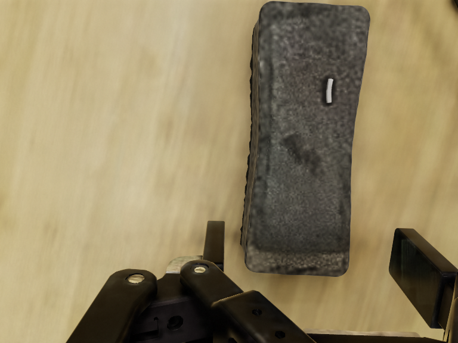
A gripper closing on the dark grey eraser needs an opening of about 0.050 m.
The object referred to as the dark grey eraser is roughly 0.123 m long.
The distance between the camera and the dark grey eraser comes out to 0.174 m.
